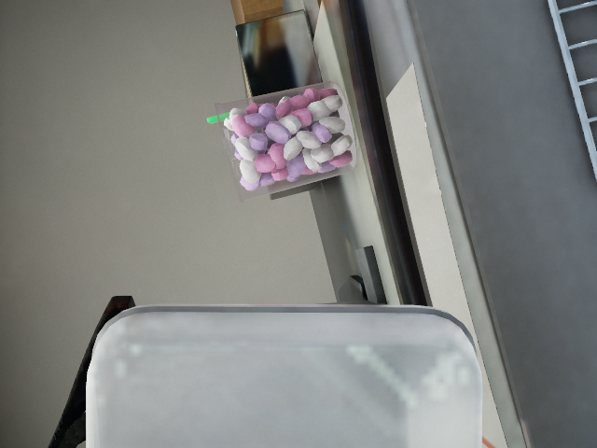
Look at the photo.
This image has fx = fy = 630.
In this image, the depth of the spot at 230,321 is roughly 9cm.
Seen from the camera, the glass-topped case seen at 410,282 lies at a depth of 52cm.
Looking through the camera, the spot at 196,404 is about 9cm away.
The camera depth at the spot at 402,402 is 9cm.
